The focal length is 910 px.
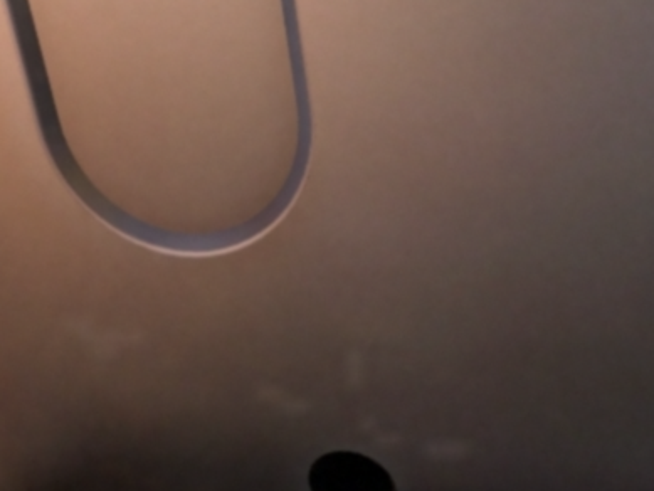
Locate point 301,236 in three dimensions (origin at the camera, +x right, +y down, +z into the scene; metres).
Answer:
(-0.002, -0.001, 0.074)

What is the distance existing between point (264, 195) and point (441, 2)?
0.022 m

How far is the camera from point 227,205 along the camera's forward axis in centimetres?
7.6

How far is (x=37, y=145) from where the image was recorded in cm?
7.7

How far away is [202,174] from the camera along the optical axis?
0.075 meters

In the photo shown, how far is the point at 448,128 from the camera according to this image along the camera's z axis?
6.7 cm

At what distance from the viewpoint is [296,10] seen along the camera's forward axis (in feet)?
0.216

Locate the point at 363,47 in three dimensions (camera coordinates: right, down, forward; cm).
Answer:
(0.3, -1.4, 6.6)

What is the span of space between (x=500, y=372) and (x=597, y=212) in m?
0.016

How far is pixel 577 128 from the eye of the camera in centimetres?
6.4

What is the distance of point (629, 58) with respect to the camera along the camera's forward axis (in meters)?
0.061

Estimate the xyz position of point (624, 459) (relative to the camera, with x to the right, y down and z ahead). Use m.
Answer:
(0.024, 0.018, 0.075)

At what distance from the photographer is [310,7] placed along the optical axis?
6.5cm

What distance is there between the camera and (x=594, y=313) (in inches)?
2.76

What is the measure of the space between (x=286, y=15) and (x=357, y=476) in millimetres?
47
